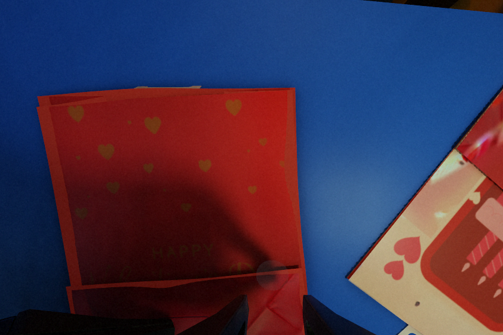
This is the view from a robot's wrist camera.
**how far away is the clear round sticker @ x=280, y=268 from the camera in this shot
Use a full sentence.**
Measured from the camera, the clear round sticker @ x=280, y=268 is 14.3cm away.

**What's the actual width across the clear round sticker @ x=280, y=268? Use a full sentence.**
The true width of the clear round sticker @ x=280, y=268 is 2.3cm.

